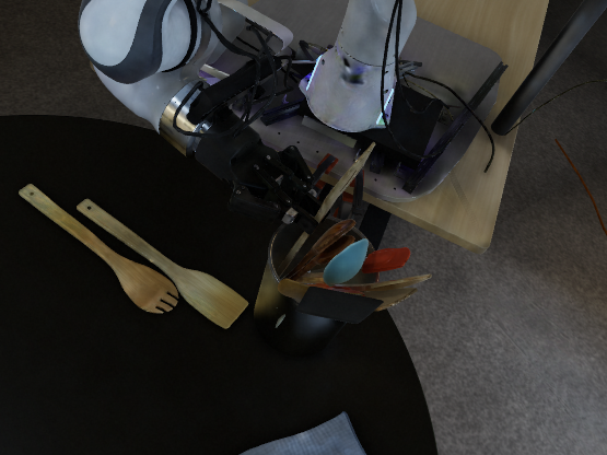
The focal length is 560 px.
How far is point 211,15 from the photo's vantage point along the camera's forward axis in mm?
646

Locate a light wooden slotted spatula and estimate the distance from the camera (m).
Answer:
(352,173), 0.597 m

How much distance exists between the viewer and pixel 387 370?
81.4 centimetres

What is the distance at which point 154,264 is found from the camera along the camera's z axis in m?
0.811

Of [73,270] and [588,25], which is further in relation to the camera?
[588,25]

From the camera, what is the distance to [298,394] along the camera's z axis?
757mm

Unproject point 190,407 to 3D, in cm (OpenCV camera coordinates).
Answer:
(-14.6, 23.3, 70.9)

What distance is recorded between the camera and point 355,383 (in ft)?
2.588

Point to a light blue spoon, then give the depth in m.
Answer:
(354, 261), 0.567 m

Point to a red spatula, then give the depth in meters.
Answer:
(394, 257), 0.672 meters

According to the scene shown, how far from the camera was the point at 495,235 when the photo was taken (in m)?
2.095

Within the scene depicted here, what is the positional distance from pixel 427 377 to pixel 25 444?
127.3 centimetres

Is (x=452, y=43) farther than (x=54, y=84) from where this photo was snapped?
No

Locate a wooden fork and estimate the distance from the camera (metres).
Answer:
(144,283), 0.788 metres

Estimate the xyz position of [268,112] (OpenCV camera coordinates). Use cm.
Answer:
(-6.7, -21.5, 105.1)

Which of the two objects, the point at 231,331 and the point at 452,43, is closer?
the point at 231,331

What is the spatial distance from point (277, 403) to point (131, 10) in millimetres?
508

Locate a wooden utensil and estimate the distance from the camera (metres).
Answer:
(376, 287), 0.594 metres

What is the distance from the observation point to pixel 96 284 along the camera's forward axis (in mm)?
773

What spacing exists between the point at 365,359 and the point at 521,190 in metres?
1.679

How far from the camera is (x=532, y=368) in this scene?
1.798m

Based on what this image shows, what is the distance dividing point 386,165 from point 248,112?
0.509 m
